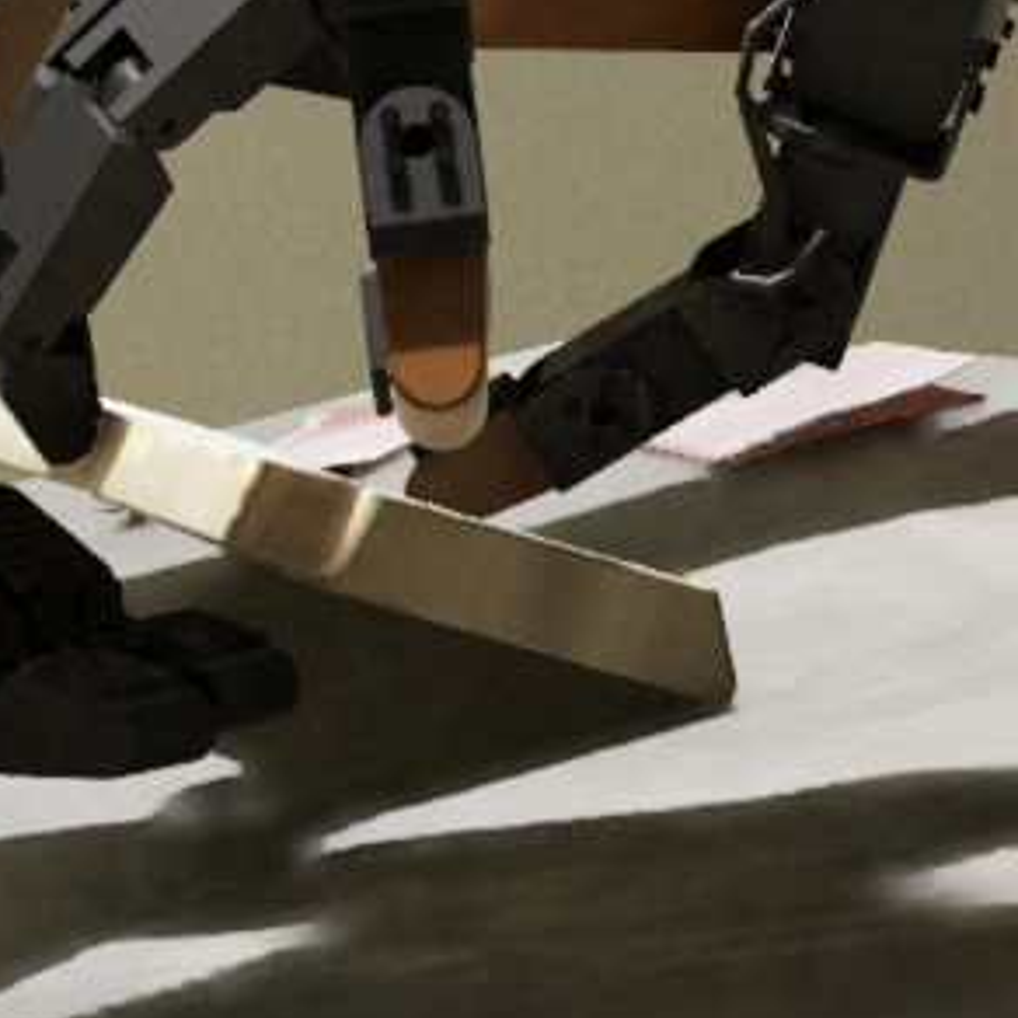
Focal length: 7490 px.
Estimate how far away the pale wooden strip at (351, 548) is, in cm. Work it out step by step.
Real size ≈ 1.9 cm
Edges: (338, 592), (372, 484)
Size in the image = sqrt((372 - 338)^2 + (592 - 484)^2) = 113 px
Depth = focal length * real size / size in the image = 7490 * 1.9 / 113 = 125.9 cm
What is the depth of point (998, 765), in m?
1.136
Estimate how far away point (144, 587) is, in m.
1.646
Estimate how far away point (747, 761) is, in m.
1.199
